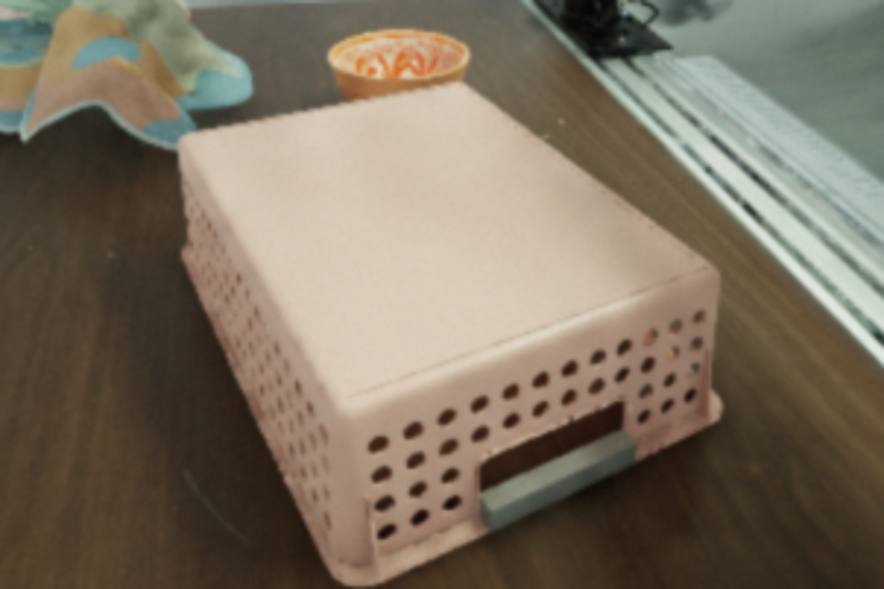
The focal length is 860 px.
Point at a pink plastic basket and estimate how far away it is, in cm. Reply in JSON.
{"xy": [440, 303], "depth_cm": 37.6}
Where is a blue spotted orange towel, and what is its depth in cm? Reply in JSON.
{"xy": [106, 42], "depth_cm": 62.0}
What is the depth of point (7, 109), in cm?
68.5
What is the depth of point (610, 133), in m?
0.73
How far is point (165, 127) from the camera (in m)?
0.64
